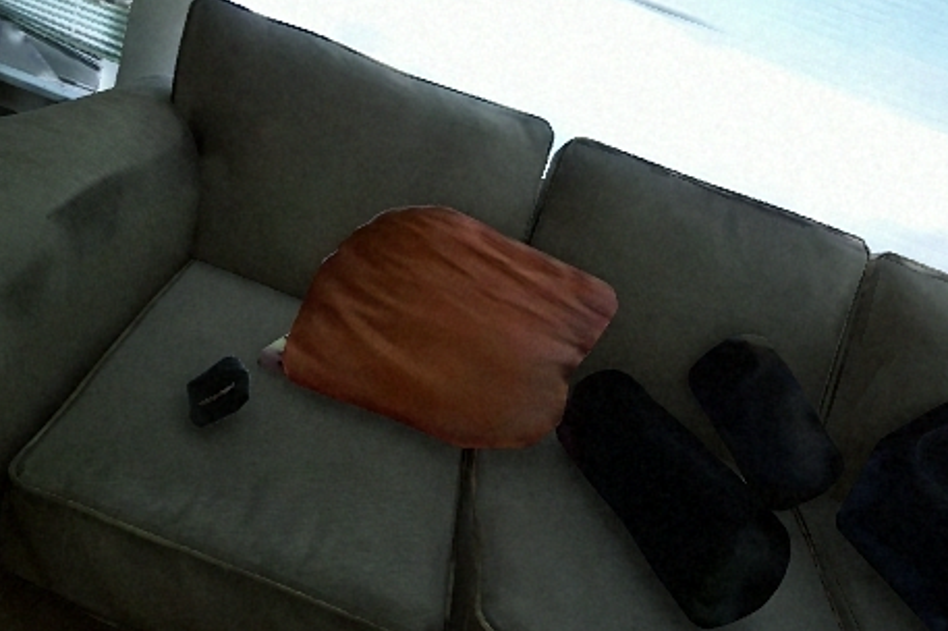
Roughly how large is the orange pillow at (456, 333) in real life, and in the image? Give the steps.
Real size ≈ 41.4 cm
Edge pixels: (317, 270), (568, 384)
Size in pixels = √((568 - 317)² + (384 - 270)²) = 276 px
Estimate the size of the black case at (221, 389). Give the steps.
Real size ≈ 8.9 cm
Edge pixels: (188, 412), (248, 372)
Size in pixels = √((248 - 188)² + (412 - 372)²) = 72 px
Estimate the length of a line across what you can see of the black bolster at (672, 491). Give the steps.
Real size ≈ 15.1 cm
Edge pixels: (625, 527), (718, 458)
Size in pixels = √((718 - 625)² + (527 - 458)²) = 116 px
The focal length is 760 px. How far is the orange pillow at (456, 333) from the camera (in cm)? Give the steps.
Distance from the camera = focal length · real size / size in pixels = 760 · 41.4 / 276 = 114.0 cm
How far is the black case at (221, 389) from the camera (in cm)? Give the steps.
Distance from the camera = focal length · real size / size in pixels = 760 · 8.9 / 72 = 93.9 cm
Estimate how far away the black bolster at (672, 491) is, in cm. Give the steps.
Distance from the camera = focal length · real size / size in pixels = 760 · 15.1 / 116 = 98.9 cm
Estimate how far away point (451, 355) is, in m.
1.11
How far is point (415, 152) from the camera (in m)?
1.35
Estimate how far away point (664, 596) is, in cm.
97.4
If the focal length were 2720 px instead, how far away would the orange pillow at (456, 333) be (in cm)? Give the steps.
Distance from the camera = focal length · real size / size in pixels = 2720 · 41.4 / 276 = 408.0 cm
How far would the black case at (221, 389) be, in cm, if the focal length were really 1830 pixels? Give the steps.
Distance from the camera = focal length · real size / size in pixels = 1830 · 8.9 / 72 = 226.2 cm
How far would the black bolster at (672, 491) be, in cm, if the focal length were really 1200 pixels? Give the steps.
Distance from the camera = focal length · real size / size in pixels = 1200 · 15.1 / 116 = 156.2 cm
